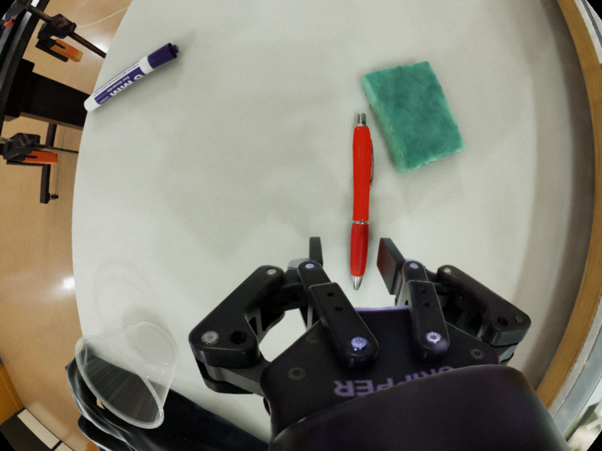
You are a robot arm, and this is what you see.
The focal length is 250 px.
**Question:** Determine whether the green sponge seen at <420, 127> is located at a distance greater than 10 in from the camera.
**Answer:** No.

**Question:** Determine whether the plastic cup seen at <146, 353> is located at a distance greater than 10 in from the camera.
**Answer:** No.

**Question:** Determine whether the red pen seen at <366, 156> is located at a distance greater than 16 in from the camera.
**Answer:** No.

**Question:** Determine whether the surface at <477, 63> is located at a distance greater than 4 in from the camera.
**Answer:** Yes.

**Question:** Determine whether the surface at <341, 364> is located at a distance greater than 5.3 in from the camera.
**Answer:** No.

